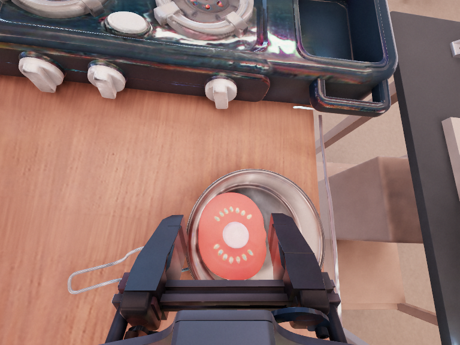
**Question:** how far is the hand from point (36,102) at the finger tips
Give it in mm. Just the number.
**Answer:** 193

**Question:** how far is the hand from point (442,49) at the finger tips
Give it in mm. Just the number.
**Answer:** 349

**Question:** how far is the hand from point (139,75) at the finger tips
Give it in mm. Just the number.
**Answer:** 138

